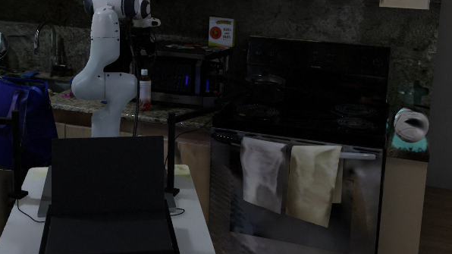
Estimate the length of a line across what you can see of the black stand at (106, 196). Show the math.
True size ≈ 34.0 cm
Edges: (51, 200), (164, 193)
Size in pixels = sqrt((164 - 51)^2 + (200 - 193)^2) = 113 px
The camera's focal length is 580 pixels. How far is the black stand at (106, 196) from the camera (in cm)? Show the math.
Distance = focal length * true size / size in pixels = 580 * 34.0 / 113 = 174.5 cm
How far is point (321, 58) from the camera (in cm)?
298.2
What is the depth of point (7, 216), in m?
2.717
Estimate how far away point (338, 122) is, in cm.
255.6
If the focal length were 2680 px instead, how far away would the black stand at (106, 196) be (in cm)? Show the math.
Distance = focal length * true size / size in pixels = 2680 * 34.0 / 113 = 806.4 cm
